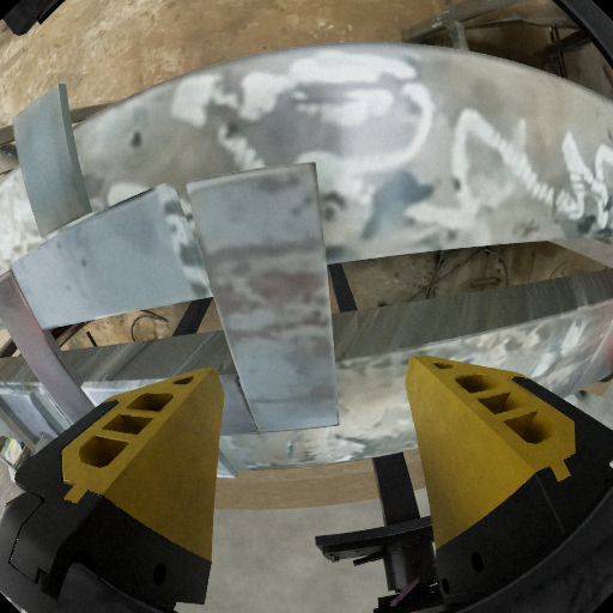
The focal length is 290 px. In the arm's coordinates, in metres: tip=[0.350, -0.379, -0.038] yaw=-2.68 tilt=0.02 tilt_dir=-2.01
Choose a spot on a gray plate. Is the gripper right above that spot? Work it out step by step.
Gray plate: at (280, 357)
Spot straight below the gripper: (311, 342)
Error right in the picture: about -0.013 m
Error up in the picture: about -0.007 m
Picture right, in the arm's axes = (cos(yaw), sin(yaw)) = (cos(-2.68), sin(-2.68)) = (-0.895, -0.445)
Picture up, in the arm's axes = (-sin(yaw), cos(yaw)) = (0.445, -0.895)
Move = error right * picture right + error up * picture up = -0.013 * (-0.895, -0.445) + (-0.007) * (0.445, -0.895) = (0.009, 0.012) m
New position = tip + move = (0.350, -0.379) + (0.009, 0.012) = (0.359, -0.367) m
Distance to move = sqrt(0.009^2 + 0.012^2) = 0.015 m
Lined up (within 0.02 m)? 0.015 < 0.02, so yes
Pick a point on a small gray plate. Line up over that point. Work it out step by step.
Small gray plate: at (60, 158)
Spot straight below the gripper: (311, 342)
Error right in the picture: about -0.086 m
Error up in the picture: about 0.086 m
Picture right, in the arm's axes = (cos(yaw), sin(yaw)) = (cos(-2.68), sin(-2.68)) = (-0.895, -0.445)
Picture up, in the arm's axes = (-sin(yaw), cos(yaw)) = (0.445, -0.895)
Move = error right * picture right + error up * picture up = -0.086 * (-0.895, -0.445) + 0.086 * (0.445, -0.895) = (0.115, -0.039) m
New position = tip + move = (0.350, -0.379) + (0.115, -0.039) = (0.465, -0.418) m
Distance to move = sqrt(0.115^2 + (-0.039)^2) = 0.121 m
Lined up to begin with (within 0.02 m)? 0.121 >= 0.02, so no
